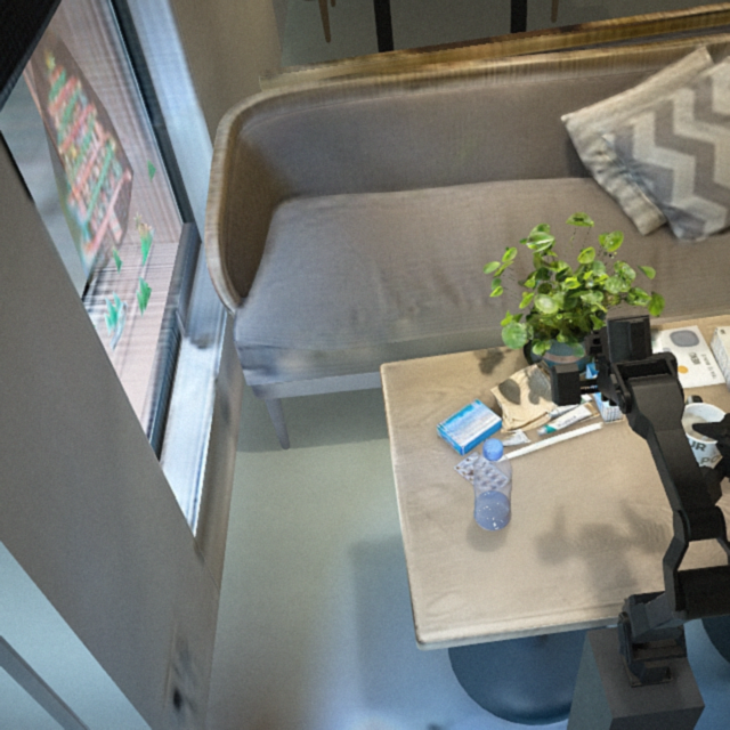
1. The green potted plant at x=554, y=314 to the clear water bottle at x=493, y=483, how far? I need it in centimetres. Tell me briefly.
~36 centimeters
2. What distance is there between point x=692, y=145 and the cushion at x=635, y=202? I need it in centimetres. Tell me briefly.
About 21 centimeters.
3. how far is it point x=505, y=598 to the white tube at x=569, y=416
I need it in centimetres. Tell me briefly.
About 41 centimeters.
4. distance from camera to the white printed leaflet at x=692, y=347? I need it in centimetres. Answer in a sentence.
I'd say 173 centimeters.
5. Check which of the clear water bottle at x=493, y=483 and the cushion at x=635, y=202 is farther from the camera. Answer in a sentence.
The cushion is further.
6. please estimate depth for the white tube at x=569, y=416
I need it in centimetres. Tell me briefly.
Roughly 162 centimeters from the viewpoint.
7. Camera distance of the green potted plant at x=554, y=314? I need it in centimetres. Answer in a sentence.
The depth is 153 centimeters.
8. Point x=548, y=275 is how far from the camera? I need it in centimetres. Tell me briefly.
Close to 161 centimeters.
